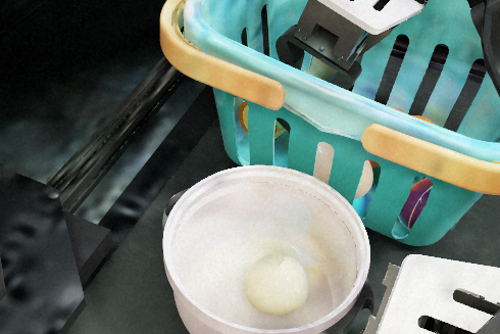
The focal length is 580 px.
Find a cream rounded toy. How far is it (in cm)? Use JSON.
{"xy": [287, 293], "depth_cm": 36.1}
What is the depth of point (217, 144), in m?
0.47
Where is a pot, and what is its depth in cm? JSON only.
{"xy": [330, 242], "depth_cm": 38.4}
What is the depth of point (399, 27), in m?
0.46
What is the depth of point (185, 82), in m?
0.52
